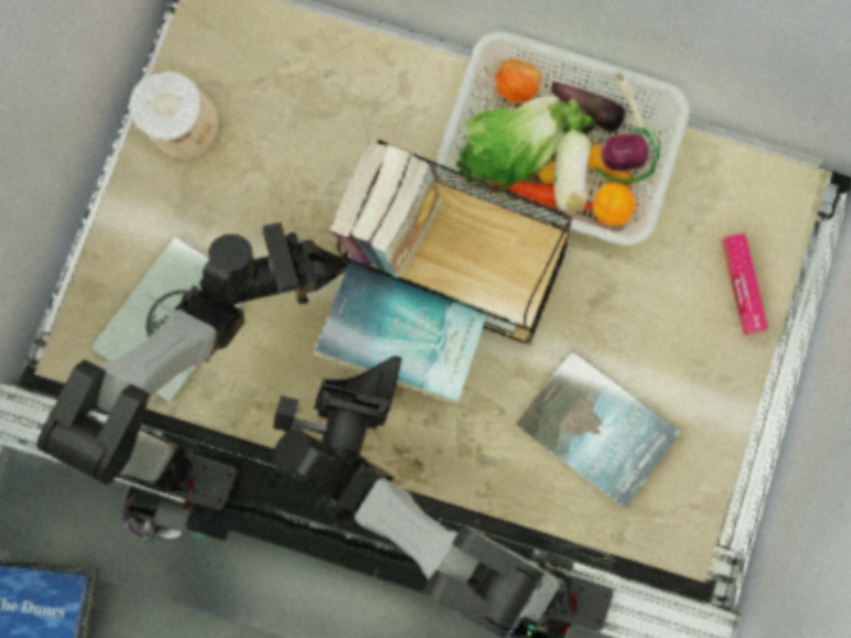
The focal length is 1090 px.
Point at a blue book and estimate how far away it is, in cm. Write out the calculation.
Pixel: (427, 325)
Edge pixels: (331, 308), (471, 360)
Apparent span = sqrt((471 - 331)^2 + (360 - 308)^2) = 149 px
Physical span: about 21.5 cm
Depth = focal length * physical span / apparent span = 1090 * 21.5 / 149 = 157.3 cm
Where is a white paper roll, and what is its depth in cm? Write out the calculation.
Pixel: (196, 122)
Edge pixels: (139, 82), (211, 144)
Apparent span = sqrt((211 - 139)^2 + (144 - 82)^2) = 95 px
Physical span: about 14.2 cm
Depth = focal length * physical span / apparent span = 1090 * 14.2 / 95 = 162.9 cm
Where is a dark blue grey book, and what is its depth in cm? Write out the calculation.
Pixel: (573, 406)
Edge pixels: (543, 387), (653, 470)
Apparent span = sqrt((653 - 543)^2 + (470 - 387)^2) = 138 px
Physical span: about 21.6 cm
Depth = focal length * physical span / apparent span = 1090 * 21.6 / 138 = 170.6 cm
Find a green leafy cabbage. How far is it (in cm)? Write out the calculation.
Pixel: (510, 158)
Edge pixels: (460, 158), (568, 131)
Apparent span = sqrt((568 - 460)^2 + (158 - 131)^2) = 111 px
Physical span: about 17.6 cm
Depth = focal length * physical span / apparent span = 1090 * 17.6 / 111 = 172.8 cm
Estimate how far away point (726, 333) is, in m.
1.770
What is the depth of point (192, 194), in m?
1.758
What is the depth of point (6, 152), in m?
1.508
